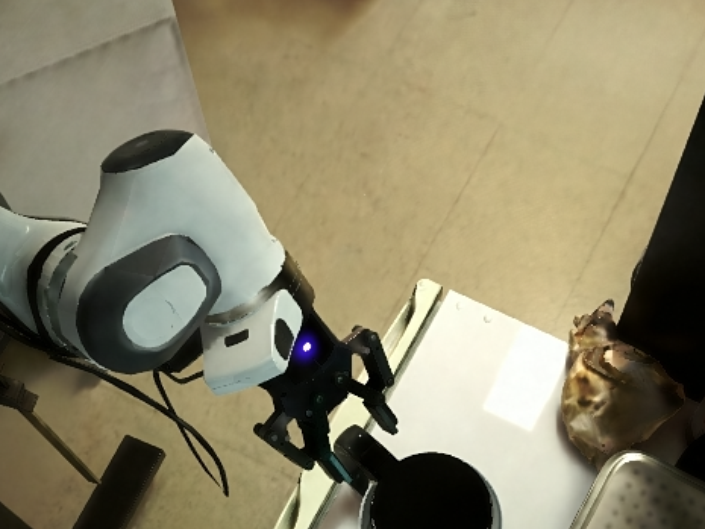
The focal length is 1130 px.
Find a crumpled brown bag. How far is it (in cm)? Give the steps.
Pixel: (640, 397)
Endpoints: (568, 343), (647, 438)
Apparent span = sqrt((647 - 568)**2 + (438 - 343)**2) = 124 px
Real span ~ 14.6 cm
Depth = focal length * real span / apparent span = 1130 * 14.6 / 124 = 133.0 cm
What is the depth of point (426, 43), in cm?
252.3
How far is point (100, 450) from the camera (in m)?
2.158
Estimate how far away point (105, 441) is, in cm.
216.5
